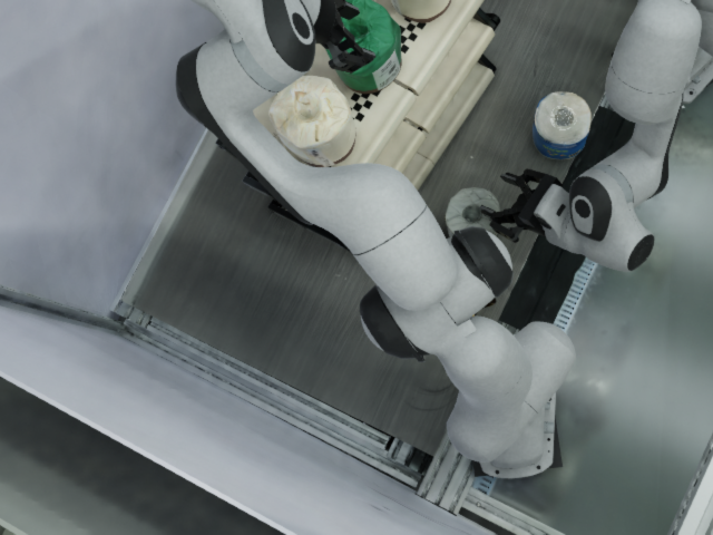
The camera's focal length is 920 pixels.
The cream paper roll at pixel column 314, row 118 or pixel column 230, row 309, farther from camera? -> pixel column 230, row 309
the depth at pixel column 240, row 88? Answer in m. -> 1.07 metres
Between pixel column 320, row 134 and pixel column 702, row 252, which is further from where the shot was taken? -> pixel column 702, row 252
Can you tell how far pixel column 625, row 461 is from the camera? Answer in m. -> 1.78 metres
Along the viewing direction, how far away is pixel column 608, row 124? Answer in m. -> 1.90 metres
